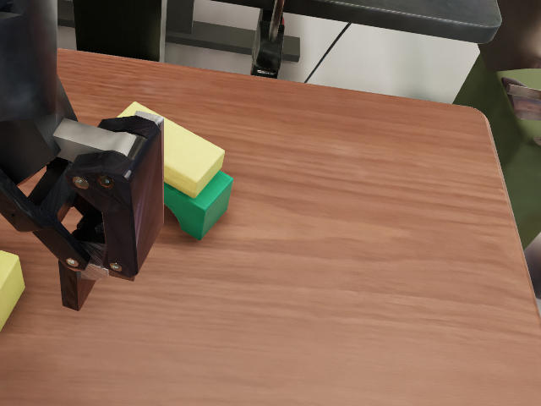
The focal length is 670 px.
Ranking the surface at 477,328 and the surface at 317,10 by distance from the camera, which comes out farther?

surface at 317,10

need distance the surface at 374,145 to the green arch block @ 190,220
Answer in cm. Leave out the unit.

14.9

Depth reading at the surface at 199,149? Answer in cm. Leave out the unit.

36.1

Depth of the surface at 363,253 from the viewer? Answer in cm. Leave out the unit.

39.6

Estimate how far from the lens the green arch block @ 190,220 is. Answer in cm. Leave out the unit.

36.9

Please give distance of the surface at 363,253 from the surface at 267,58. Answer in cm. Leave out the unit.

18.6

